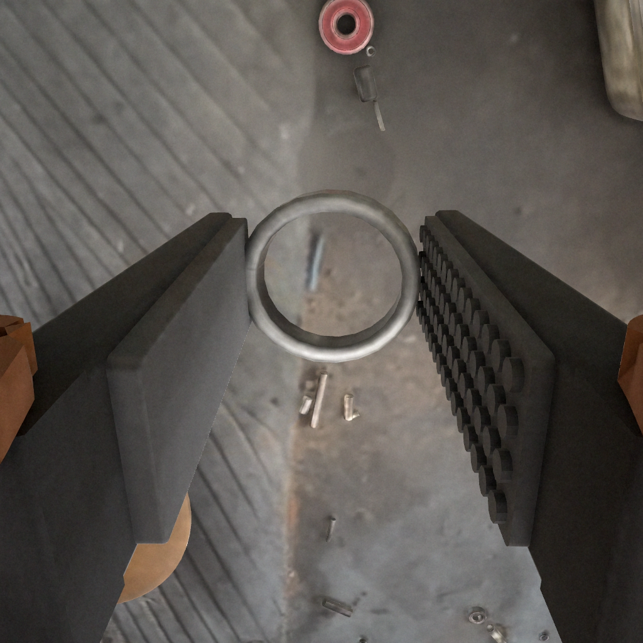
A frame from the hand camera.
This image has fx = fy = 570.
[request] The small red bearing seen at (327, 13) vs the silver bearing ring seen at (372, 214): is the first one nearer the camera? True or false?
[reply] false
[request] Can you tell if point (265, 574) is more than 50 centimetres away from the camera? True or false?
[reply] false
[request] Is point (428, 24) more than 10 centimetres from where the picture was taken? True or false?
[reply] true
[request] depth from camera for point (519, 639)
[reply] 30.9 centimetres
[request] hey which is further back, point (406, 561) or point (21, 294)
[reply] point (406, 561)
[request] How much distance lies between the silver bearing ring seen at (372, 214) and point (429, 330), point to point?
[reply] 2.2 centimetres
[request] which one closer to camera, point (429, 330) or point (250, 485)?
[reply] point (429, 330)
